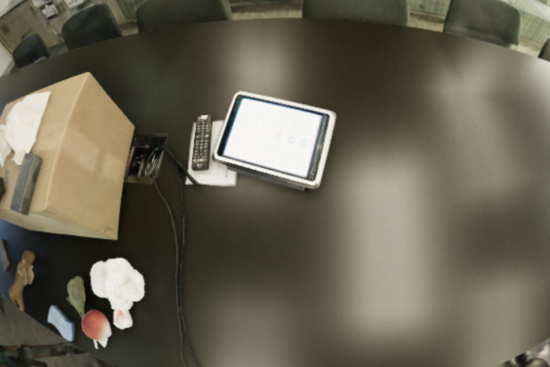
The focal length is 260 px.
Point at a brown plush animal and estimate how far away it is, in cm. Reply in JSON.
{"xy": [25, 264], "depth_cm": 45.9}
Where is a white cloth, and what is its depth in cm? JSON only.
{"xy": [13, 134], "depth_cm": 36.6}
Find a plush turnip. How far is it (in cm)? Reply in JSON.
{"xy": [76, 288], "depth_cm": 45.4}
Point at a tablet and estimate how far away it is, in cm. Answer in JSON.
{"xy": [259, 143], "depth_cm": 63.0}
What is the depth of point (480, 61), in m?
0.83
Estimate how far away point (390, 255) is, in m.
0.54
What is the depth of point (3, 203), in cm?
33.2
